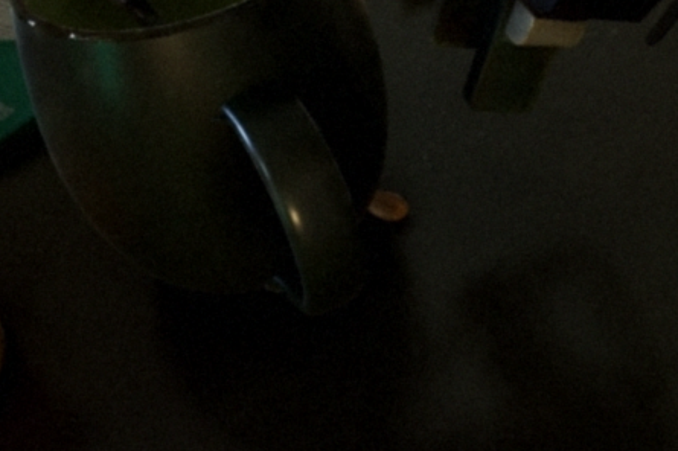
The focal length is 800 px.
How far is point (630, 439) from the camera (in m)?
0.223
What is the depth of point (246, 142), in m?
0.189
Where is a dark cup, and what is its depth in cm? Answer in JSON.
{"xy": [250, 130], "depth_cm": 18.9}
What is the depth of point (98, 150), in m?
0.204
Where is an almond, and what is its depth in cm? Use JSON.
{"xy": [381, 204], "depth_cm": 28.7}
